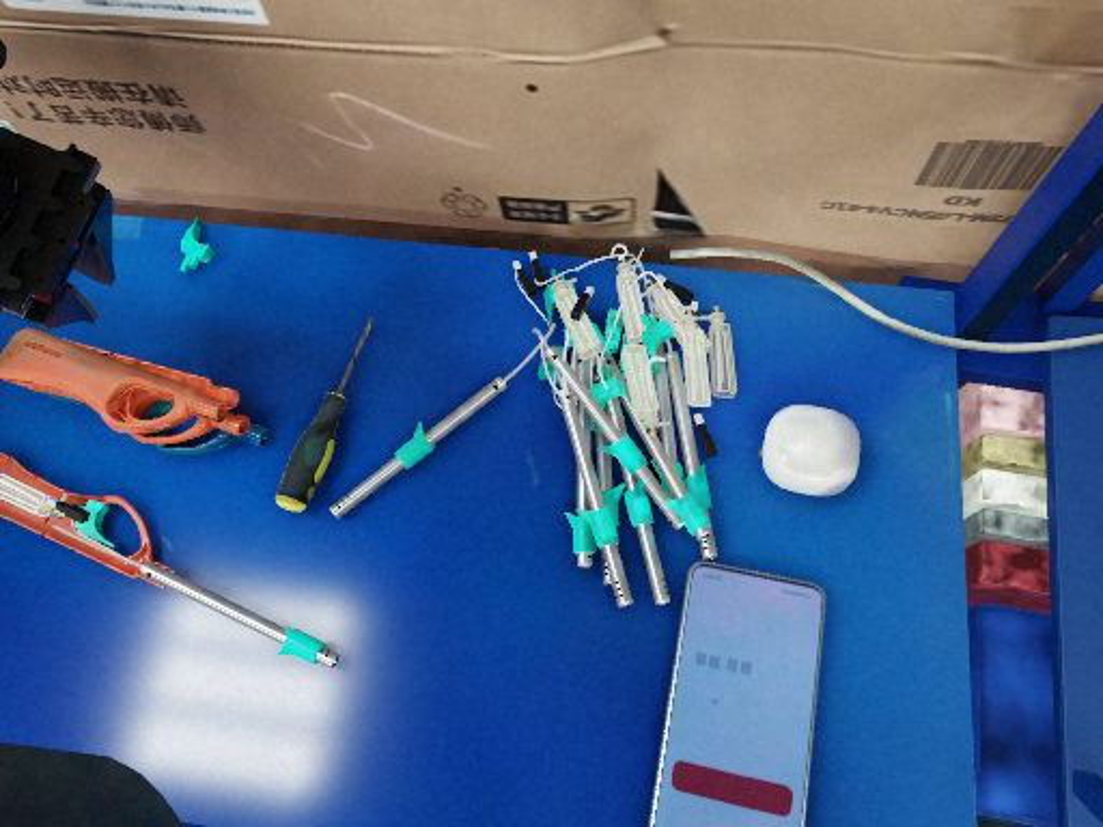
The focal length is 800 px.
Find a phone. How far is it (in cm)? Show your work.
Pixel: (763, 698)
Edges: (667, 693), (816, 707)
Span in the image = sqrt((816 - 667)^2 + (707 - 693)^2) = 150 px
True span ≈ 7.9 cm
Depth = focal length * true span / span in the image = 800 * 7.9 / 150 = 42.1 cm
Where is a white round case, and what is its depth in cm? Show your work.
Pixel: (819, 442)
Edges: (765, 438), (859, 462)
Span in the image = sqrt((859 - 765)^2 + (462 - 438)^2) = 97 px
True span ≈ 5.4 cm
Depth = focal length * true span / span in the image = 800 * 5.4 / 97 = 44.5 cm
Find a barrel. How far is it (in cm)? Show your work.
Pixel: (636, 487)
Edges: (630, 474), (663, 605)
Span in the image = sqrt((663 - 630)^2 + (605 - 474)^2) = 135 px
True span ≈ 7.8 cm
Depth = focal length * true span / span in the image = 800 * 7.8 / 135 = 46.2 cm
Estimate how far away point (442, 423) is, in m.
0.501
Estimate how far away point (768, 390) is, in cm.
50.7
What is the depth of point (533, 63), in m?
0.403
